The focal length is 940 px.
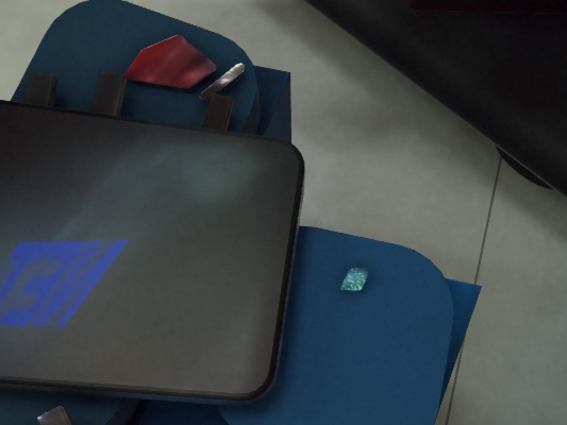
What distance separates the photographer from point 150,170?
47.1 cm

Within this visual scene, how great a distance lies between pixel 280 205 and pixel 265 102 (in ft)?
0.38

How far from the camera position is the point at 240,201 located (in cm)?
46.6

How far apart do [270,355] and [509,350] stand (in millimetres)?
423

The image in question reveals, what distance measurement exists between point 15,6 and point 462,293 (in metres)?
0.59

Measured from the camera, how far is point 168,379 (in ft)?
1.45

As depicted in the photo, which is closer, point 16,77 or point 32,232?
point 32,232

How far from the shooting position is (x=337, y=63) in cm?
89.4

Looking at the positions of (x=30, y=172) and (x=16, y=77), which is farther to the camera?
(x=16, y=77)

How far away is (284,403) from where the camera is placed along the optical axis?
469 millimetres

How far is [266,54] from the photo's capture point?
89.8 centimetres

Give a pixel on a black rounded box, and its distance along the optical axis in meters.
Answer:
(117,299), 0.452 meters

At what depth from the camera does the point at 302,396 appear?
47.0 centimetres

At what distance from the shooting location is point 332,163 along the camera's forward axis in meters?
0.86

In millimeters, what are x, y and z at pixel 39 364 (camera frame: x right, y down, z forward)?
(-116, 73, 443)

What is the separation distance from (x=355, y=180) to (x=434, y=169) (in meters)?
0.07

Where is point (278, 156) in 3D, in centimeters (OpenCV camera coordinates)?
(-0.3, -2.8, 47.2)

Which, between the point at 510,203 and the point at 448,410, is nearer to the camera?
the point at 448,410
